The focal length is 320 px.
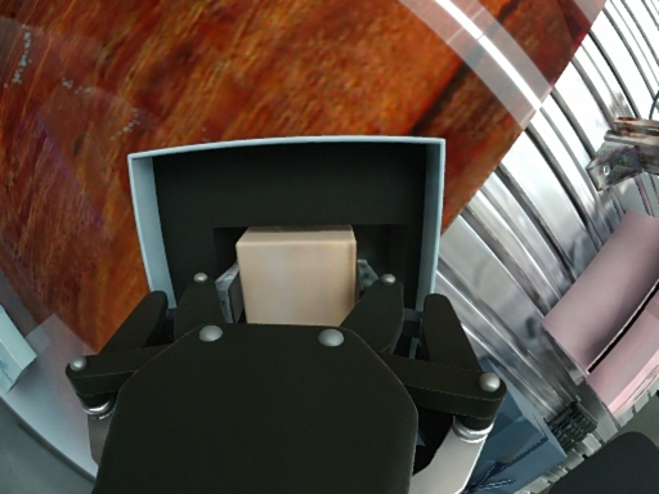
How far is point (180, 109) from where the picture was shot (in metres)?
0.18

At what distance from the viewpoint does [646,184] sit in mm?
195

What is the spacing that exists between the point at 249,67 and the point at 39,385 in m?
0.49

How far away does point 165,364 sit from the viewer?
0.07 m

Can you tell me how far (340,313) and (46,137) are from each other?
282 mm

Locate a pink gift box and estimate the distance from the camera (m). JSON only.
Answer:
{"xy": [631, 362], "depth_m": 0.146}

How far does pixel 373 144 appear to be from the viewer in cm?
14.2

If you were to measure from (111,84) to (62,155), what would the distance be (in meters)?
0.08

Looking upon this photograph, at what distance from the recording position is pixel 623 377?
0.15 meters

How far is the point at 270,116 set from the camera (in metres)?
0.19

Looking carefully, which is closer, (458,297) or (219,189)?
(219,189)

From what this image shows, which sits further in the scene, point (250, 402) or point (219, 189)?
point (219, 189)

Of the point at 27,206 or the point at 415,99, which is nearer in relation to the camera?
the point at 415,99

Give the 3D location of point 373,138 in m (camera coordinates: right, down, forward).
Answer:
(0.018, -0.044, 0.123)

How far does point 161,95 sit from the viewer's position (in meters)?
0.18

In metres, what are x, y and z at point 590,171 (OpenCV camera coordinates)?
(0.211, -0.061, 0.191)

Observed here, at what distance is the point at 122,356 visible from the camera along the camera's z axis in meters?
0.07

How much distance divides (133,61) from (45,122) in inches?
4.22
